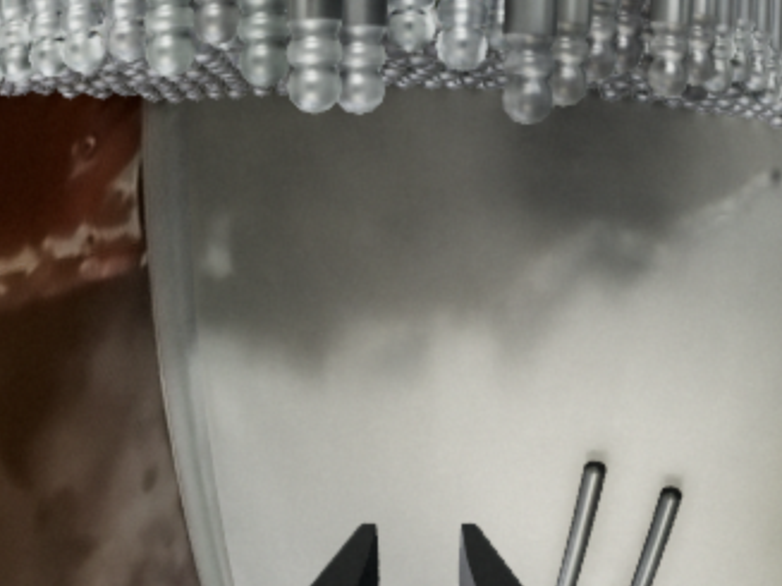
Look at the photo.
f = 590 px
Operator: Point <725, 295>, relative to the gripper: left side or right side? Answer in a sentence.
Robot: Relative to the gripper, point <725, 295> is on the right.
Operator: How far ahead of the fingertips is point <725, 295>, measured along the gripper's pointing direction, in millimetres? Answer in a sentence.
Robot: The forward offset of point <725, 295> from the gripper's fingertips along the approach axis is 99 mm.
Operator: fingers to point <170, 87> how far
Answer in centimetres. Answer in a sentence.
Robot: The straight-line distance between the gripper tips and point <170, 87> is 18.6 cm.
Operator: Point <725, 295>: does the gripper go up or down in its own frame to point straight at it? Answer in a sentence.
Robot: For pointing at point <725, 295>, the required vertical shift in the gripper's own frame is up.
